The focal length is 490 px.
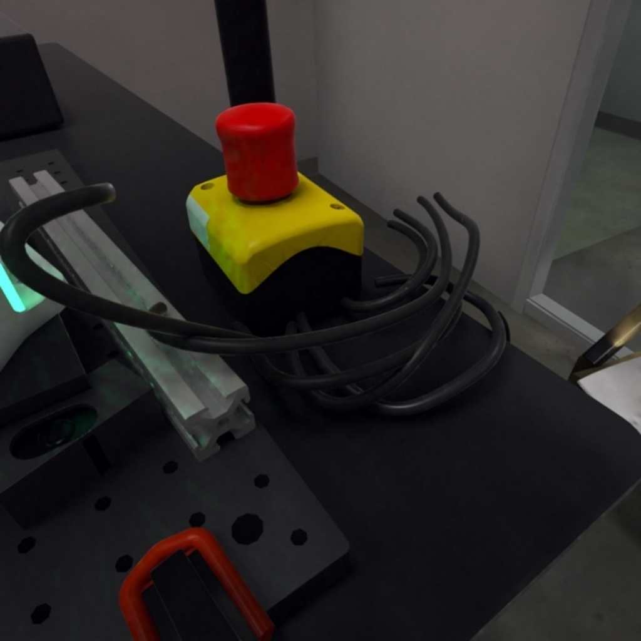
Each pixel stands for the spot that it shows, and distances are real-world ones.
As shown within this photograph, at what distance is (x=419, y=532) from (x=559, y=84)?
53.19 inches

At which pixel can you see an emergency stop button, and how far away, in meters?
(250, 161), 0.227 meters

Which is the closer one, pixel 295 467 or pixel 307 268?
pixel 295 467

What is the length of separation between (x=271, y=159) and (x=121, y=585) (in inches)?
7.02

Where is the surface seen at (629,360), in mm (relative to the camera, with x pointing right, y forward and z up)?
(544, 864, -71)

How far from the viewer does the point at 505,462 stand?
0.199 m

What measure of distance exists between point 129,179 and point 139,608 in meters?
0.378

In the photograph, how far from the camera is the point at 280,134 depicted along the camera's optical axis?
222 mm

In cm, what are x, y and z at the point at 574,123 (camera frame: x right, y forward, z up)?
(62.5, 120.9, 48.6)

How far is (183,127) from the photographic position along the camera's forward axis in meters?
0.539

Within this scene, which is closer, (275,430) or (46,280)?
(46,280)

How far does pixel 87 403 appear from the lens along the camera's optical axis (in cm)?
18.0

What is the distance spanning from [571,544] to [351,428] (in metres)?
0.092

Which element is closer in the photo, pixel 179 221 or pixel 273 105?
pixel 273 105

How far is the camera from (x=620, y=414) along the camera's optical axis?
0.787 metres

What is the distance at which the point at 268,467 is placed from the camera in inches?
7.12

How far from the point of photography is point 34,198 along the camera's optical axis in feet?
1.019

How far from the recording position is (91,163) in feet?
1.529
